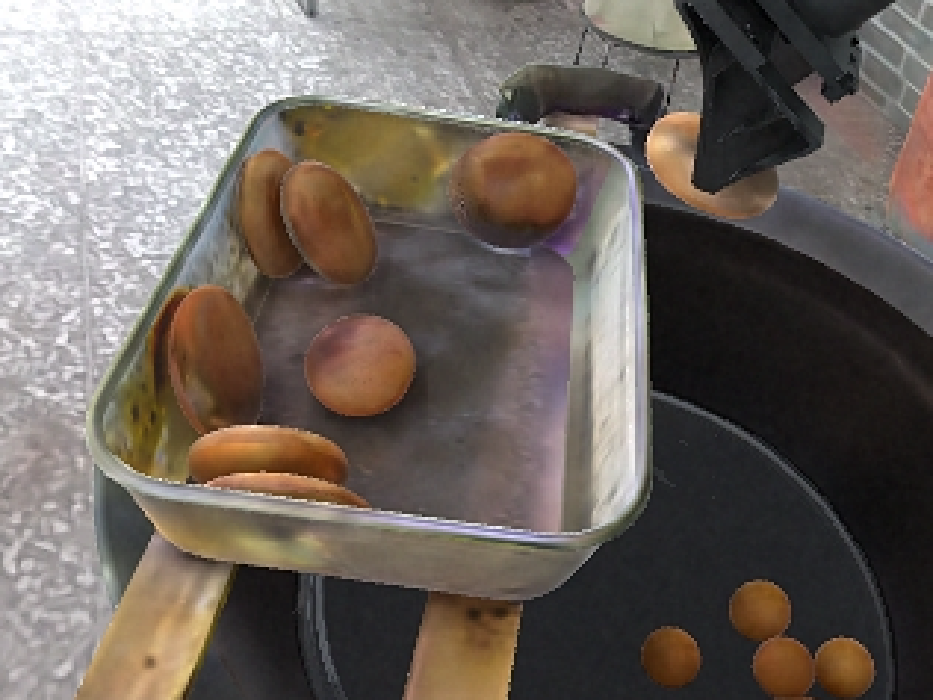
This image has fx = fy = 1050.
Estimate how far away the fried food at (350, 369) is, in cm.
59.7
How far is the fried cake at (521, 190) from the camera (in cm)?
69.2
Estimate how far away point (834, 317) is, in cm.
83.0
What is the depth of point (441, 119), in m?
0.697
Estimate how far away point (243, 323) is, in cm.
55.8
